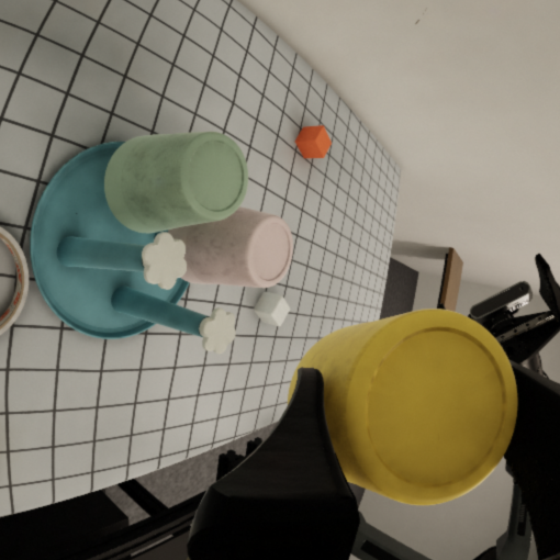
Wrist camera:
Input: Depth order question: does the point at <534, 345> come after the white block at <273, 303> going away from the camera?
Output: no
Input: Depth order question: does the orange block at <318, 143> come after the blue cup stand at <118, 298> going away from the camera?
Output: yes
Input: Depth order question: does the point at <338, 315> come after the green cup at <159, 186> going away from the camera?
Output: yes
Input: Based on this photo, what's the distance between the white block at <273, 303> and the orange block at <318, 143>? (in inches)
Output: The distance is about 9.3 in.
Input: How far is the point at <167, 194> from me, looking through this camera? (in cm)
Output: The camera is 20.2 cm from the point at <167, 194>.
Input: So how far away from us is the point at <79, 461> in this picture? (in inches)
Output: It's about 11.6 in away.
